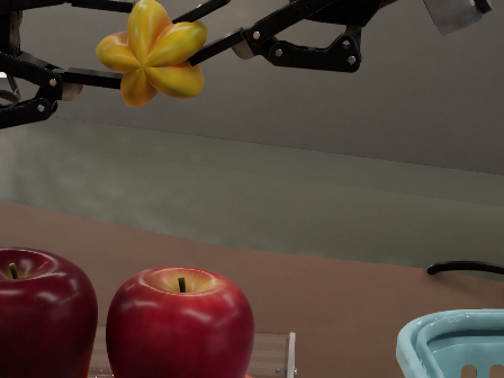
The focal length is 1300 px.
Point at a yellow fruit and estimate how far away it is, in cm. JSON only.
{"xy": [167, 70], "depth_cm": 80.0}
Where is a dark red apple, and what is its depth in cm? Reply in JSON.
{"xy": [44, 304], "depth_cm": 64.1}
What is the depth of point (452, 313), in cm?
85.6
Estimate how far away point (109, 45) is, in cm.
80.9
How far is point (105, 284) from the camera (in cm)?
141.1
